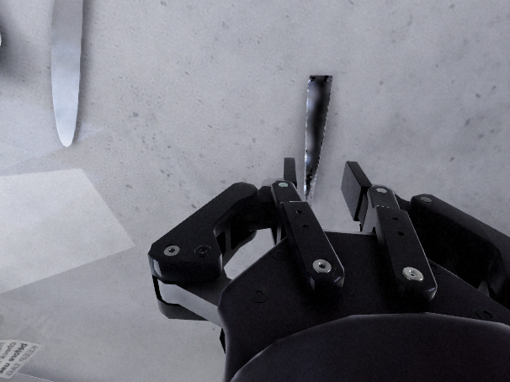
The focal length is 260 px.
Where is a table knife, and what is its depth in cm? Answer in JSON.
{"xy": [72, 25], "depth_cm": 16.6}
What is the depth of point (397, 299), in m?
0.071
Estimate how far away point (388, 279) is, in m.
0.074
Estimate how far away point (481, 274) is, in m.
0.103
